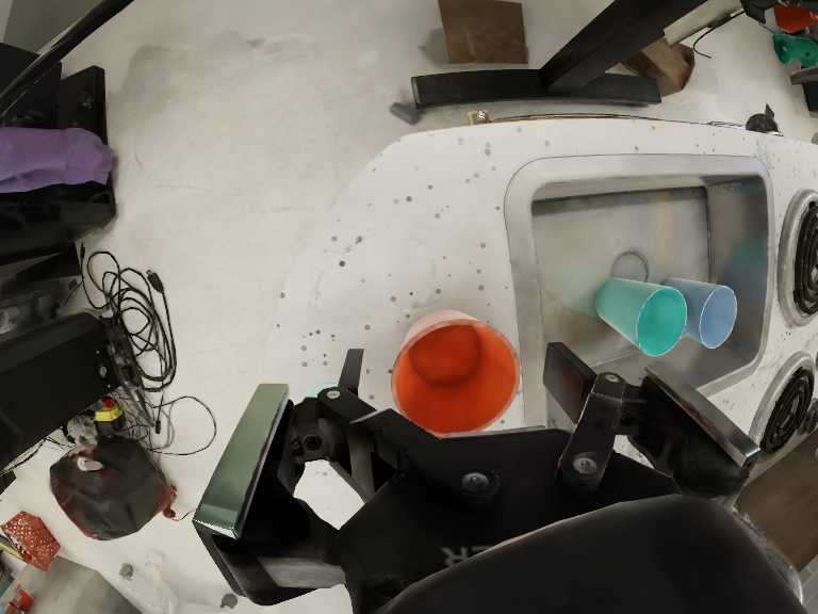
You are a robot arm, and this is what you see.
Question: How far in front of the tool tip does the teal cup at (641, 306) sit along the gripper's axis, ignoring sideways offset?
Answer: Roughly 2.7 cm.

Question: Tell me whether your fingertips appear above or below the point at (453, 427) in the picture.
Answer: The fingertips appear above the point at (453, 427) in the picture.

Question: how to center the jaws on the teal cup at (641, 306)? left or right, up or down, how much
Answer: 12.7 cm to the right and 1.2 cm up, then it's aligned.

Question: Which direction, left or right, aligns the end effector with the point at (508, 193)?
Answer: Right!

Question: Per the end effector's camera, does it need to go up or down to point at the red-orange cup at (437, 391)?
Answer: Direction: down.

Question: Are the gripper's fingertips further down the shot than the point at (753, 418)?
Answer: No.

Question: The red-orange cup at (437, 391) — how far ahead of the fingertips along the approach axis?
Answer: About 1.4 cm.

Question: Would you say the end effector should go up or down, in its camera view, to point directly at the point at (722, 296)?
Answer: Up, toward the point at (722, 296).

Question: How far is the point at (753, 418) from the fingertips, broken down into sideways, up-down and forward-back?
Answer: 32.5 cm to the right, 10.5 cm down and 1.9 cm forward, relative to the hand.

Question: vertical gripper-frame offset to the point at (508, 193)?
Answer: 7.4 cm up in the wrist view.

